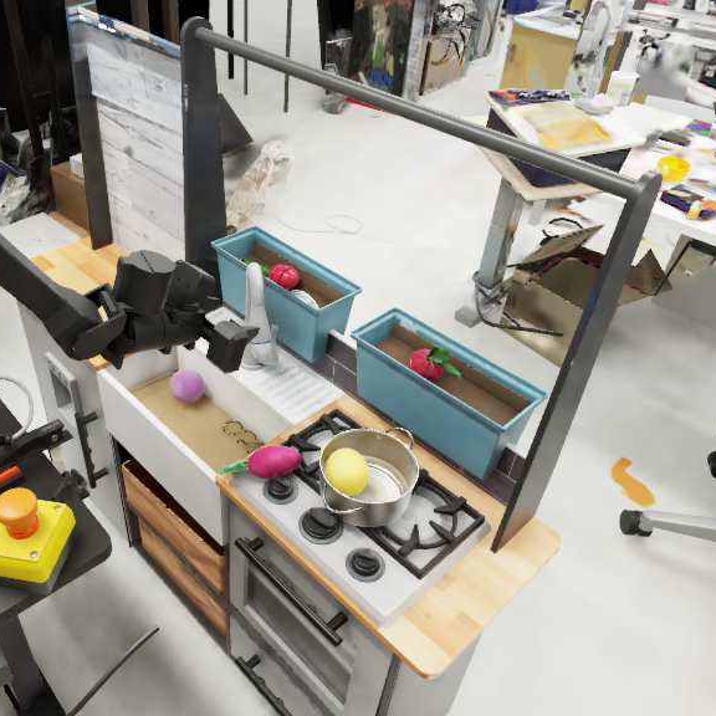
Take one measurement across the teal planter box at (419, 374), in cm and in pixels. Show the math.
Real size ≈ 27.4 cm
Edge pixels: (351, 330), (519, 439)
Size in pixels = √((519 − 351)² + (439 − 330)²) = 200 px
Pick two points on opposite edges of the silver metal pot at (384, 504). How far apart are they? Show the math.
Real size ≈ 12.9 cm
Edge pixels: (319, 477), (417, 477)
Size in pixels = 417 − 319 = 98 px
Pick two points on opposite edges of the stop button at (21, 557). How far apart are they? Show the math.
Real size ≈ 9.1 cm
Edge pixels: (11, 589), (42, 500)
Size in pixels = √((42 − 11)² + (589 − 500)²) = 94 px
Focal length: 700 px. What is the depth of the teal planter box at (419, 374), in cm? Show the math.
Distance from the camera = focal length × real size / size in pixels = 700 × 27.4 / 200 = 95.9 cm
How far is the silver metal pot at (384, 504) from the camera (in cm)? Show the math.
Distance from the camera = focal length × real size / size in pixels = 700 × 12.9 / 98 = 92.1 cm
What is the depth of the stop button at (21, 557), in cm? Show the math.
Distance from the camera = focal length × real size / size in pixels = 700 × 9.1 / 94 = 67.8 cm
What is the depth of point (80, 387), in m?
1.35
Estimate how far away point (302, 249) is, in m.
2.65
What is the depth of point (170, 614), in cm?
146.8
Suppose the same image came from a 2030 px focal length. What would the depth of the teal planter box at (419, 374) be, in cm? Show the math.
Distance from the camera = focal length × real size / size in pixels = 2030 × 27.4 / 200 = 278.1 cm
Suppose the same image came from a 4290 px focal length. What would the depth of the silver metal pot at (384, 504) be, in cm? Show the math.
Distance from the camera = focal length × real size / size in pixels = 4290 × 12.9 / 98 = 564.7 cm
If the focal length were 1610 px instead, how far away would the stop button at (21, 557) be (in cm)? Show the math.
Distance from the camera = focal length × real size / size in pixels = 1610 × 9.1 / 94 = 155.9 cm
